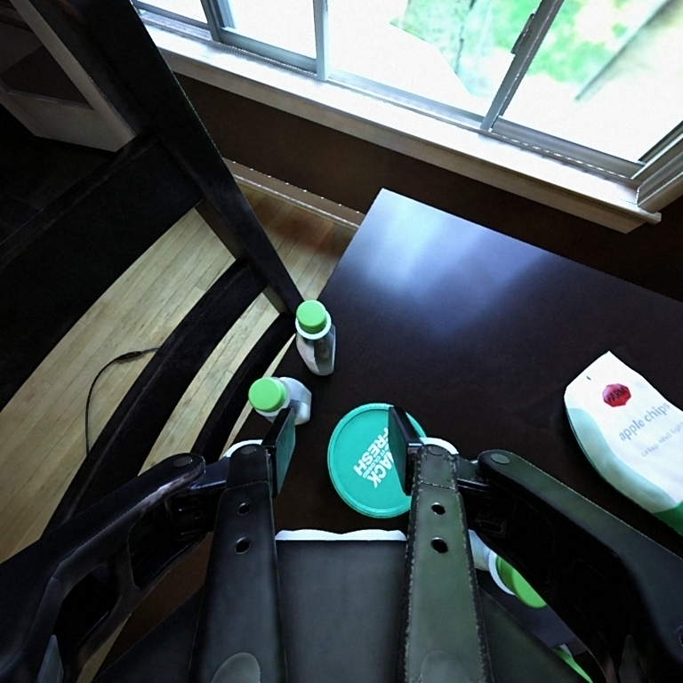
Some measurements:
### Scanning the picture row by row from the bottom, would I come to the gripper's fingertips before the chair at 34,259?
yes

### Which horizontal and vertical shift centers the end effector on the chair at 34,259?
left: 18.5 centimeters, up: 9.0 centimeters

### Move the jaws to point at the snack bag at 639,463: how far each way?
right: 35.9 centimeters, down: 12.7 centimeters

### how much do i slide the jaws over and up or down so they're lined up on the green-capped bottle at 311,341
left: 2.9 centimeters, up: 2.7 centimeters

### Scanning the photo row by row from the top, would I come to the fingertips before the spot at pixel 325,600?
yes

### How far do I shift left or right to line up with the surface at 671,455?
right: 40.1 centimeters

